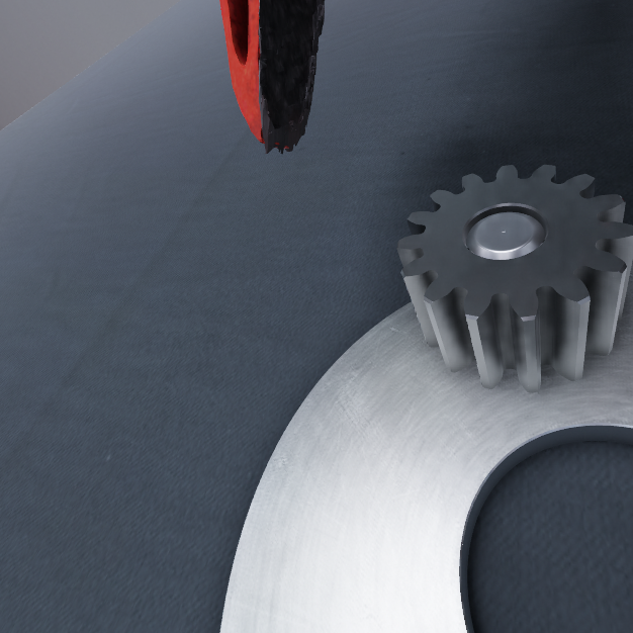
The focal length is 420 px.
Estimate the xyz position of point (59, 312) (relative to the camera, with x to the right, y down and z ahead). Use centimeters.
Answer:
(-10.9, -0.7, 19.2)

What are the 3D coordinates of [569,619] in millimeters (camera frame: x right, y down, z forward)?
(41, 46, 69)

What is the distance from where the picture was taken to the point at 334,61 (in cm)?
25.9

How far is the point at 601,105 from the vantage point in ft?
0.44

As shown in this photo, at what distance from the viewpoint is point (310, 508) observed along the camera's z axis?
3.47 inches

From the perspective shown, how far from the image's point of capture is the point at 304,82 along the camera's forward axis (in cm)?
6.9

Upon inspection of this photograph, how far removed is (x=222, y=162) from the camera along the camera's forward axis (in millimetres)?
226

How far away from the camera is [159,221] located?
21.0 cm

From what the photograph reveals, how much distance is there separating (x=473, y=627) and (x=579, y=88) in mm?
175

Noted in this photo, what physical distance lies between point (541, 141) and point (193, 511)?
0.16 meters

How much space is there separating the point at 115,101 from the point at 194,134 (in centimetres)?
20.7

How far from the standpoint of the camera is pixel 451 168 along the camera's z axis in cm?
14.6

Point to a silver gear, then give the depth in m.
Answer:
[577, 290], 0.063 m

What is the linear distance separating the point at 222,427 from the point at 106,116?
1.250ft

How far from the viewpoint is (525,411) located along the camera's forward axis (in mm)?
81
